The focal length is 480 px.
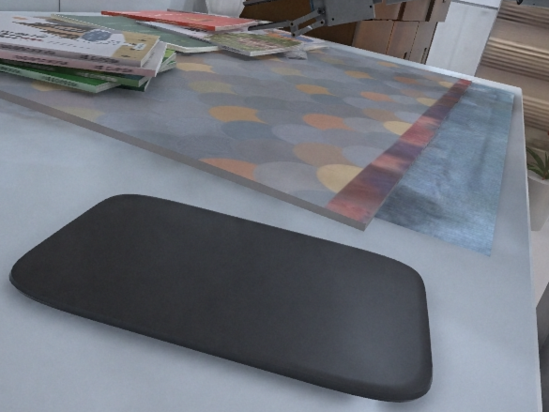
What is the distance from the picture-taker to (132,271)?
0.653 feet

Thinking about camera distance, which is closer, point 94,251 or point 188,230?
point 94,251

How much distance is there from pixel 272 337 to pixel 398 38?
1522mm

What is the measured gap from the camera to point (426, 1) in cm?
162.7

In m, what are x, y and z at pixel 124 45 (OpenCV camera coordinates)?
(-0.149, -0.160, 0.487)

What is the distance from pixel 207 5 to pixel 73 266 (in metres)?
1.04

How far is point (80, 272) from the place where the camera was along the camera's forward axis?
0.19 metres

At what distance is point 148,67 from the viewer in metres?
0.44

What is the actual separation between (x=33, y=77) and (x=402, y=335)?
373 millimetres

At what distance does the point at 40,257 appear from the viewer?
19.8 centimetres

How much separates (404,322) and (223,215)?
10.8 cm

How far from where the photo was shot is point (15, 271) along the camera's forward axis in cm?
18.8

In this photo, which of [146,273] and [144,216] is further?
[144,216]

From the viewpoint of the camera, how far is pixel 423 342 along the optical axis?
0.19m

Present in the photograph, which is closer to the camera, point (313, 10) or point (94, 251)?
point (94, 251)

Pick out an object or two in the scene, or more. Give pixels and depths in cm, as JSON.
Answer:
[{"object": "red book", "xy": [200, 21], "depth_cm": 83.9}, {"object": "picture book", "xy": [247, 41], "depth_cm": 76.7}, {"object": "black rounded slab", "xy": [363, 325], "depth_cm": 19.1}]

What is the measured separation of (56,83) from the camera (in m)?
0.41

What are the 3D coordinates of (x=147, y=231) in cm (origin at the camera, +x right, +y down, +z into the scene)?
(-5.9, 1.2, 22.9)
